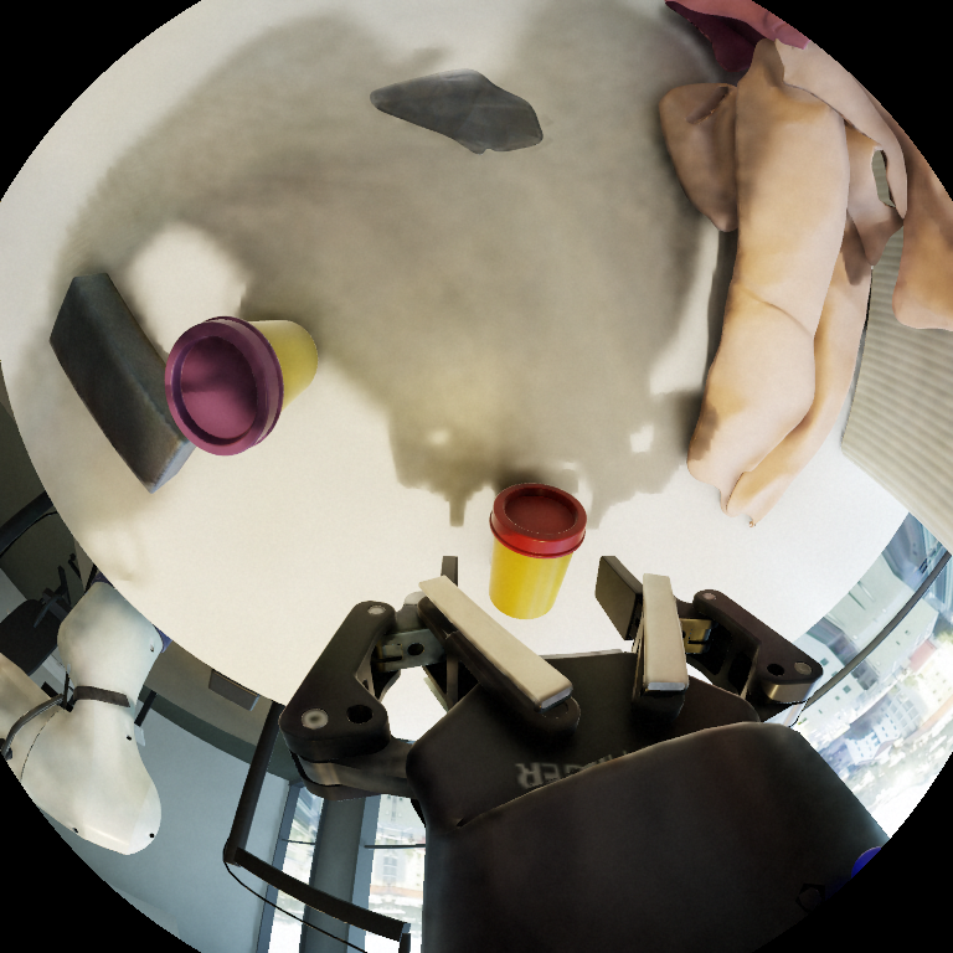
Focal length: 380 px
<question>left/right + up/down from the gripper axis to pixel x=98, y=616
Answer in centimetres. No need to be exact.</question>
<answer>39 to the left; 10 down</answer>
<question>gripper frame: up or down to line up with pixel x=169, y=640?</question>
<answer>down</answer>
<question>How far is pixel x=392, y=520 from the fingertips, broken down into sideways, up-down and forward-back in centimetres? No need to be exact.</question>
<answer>7 to the left; 2 up; 3 forward</answer>
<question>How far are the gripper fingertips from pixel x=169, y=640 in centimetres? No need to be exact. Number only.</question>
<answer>42</answer>
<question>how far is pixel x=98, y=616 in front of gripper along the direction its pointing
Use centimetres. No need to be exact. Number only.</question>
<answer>4</answer>
